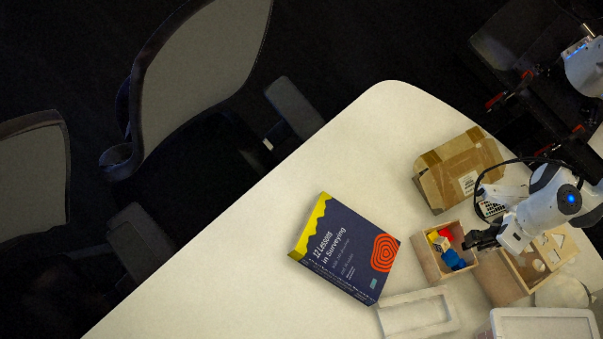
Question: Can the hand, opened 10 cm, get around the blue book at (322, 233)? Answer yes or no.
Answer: No.

